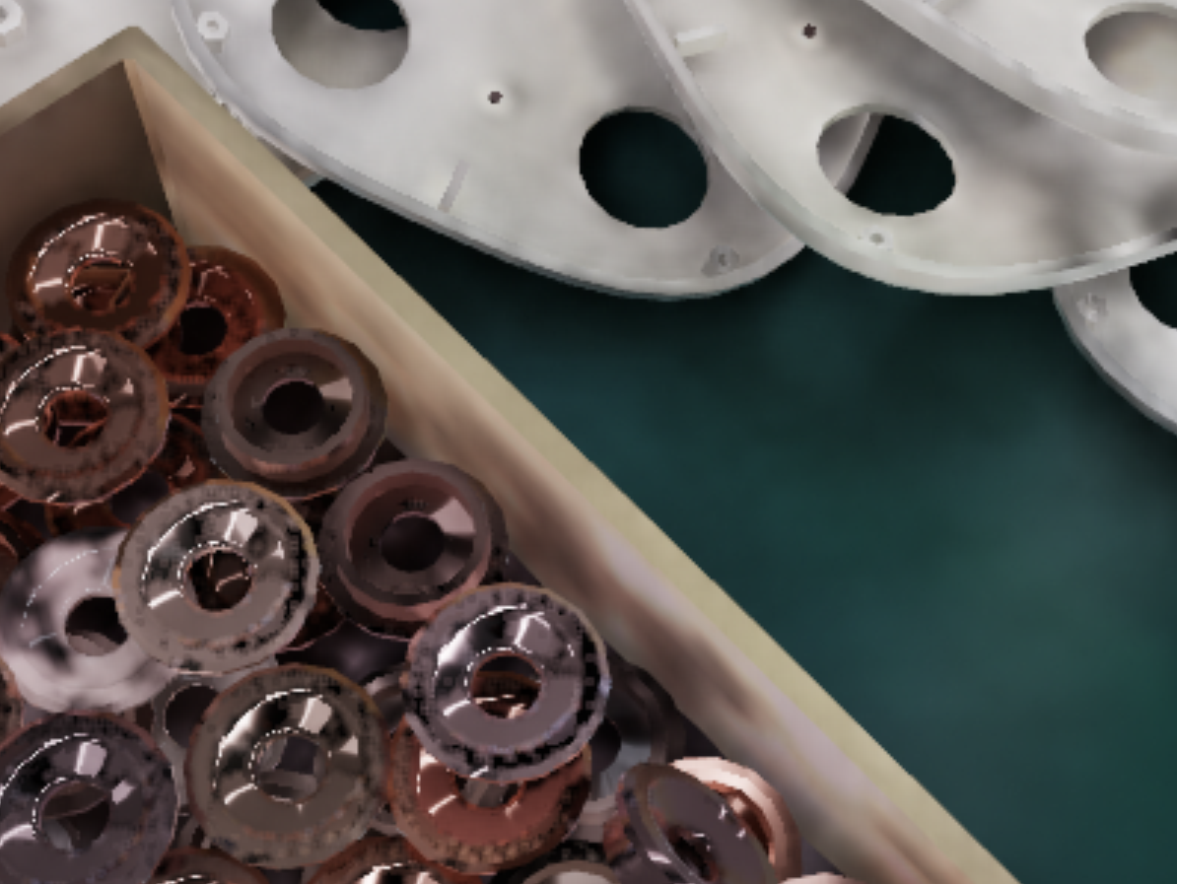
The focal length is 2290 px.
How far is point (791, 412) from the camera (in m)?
0.33
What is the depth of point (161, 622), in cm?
23.7
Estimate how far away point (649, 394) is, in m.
0.33
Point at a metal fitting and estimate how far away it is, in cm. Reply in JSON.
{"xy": [474, 625], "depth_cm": 23.7}
